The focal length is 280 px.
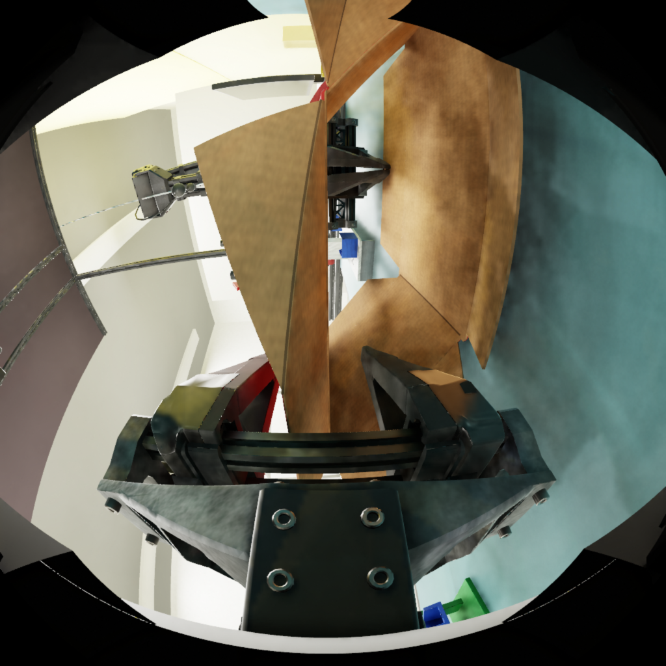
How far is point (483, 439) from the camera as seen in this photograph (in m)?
0.074

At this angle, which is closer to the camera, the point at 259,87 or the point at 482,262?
the point at 482,262

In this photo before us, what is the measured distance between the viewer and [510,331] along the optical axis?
12.0cm

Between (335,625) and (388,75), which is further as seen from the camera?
(388,75)

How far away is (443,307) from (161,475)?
19.1 cm

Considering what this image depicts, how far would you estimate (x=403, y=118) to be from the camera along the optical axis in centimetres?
20.2

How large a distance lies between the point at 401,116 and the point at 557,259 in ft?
0.699

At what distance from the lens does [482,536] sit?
5.9 cm

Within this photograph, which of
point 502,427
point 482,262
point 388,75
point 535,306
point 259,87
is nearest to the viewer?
point 502,427

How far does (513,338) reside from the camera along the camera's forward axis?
11.8 centimetres

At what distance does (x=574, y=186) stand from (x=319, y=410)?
163mm

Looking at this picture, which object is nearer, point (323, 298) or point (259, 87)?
point (323, 298)

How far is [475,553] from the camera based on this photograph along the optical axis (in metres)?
0.130

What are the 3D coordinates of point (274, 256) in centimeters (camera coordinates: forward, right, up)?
(9.0, -1.9, 2.6)

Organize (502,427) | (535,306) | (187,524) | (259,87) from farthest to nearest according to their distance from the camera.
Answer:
1. (259,87)
2. (535,306)
3. (502,427)
4. (187,524)

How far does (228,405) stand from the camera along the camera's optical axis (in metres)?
0.086

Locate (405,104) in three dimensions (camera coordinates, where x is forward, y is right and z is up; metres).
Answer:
(0.191, 0.066, 0.209)

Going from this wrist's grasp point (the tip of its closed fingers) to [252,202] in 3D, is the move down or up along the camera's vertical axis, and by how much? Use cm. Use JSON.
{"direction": "up", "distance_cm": 5.9}

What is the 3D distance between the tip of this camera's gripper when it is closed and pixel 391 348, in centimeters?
7.8

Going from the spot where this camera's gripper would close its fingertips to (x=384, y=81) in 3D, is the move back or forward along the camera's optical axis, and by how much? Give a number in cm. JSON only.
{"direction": "forward", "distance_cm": 4.9}

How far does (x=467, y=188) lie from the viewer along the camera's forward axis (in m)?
0.136

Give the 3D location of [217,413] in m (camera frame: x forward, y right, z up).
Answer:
(0.081, -0.036, -0.026)

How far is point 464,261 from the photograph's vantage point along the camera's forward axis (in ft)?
0.503

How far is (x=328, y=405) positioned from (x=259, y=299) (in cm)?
10.6

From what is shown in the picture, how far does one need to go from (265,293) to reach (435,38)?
22.0cm

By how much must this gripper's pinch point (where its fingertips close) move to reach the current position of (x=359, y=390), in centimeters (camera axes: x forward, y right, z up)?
(6.5, 2.8, -3.3)

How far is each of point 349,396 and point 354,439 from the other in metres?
0.153
